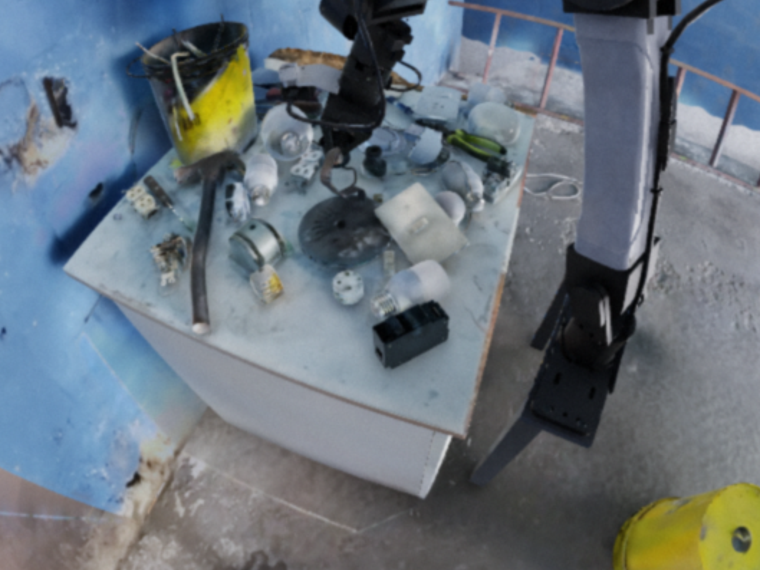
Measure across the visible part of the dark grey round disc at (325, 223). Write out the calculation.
True size ≈ 11.0 cm
Opposite edges: (299, 243), (366, 194)
Size in the image = sqrt((366 - 299)^2 + (243 - 194)^2) = 83 px
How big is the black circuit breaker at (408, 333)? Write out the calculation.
True size ≈ 8.1 cm
Opposite edges: (375, 351), (446, 313)
Size in the image = sqrt((446 - 375)^2 + (351 - 313)^2) = 81 px
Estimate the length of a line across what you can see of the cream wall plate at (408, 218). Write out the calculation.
True size ≈ 7.0 cm
Opposite edges: (398, 244), (443, 211)
Size in the image = sqrt((443 - 398)^2 + (244 - 211)^2) = 56 px
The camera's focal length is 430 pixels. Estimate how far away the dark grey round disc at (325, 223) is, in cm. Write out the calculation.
Distance = focal length * true size / size in the image = 430 * 11.0 / 83 = 57.0 cm
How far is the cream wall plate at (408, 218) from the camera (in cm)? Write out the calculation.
Distance = focal length * true size / size in the image = 430 * 7.0 / 56 = 53.8 cm
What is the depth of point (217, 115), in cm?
55.5
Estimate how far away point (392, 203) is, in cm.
53.4
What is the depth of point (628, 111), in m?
0.252
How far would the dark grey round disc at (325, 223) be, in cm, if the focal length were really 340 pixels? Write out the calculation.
Distance = focal length * true size / size in the image = 340 * 11.0 / 83 = 45.1 cm
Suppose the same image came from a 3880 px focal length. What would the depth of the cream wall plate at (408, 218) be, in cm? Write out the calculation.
Distance = focal length * true size / size in the image = 3880 * 7.0 / 56 = 485.0 cm
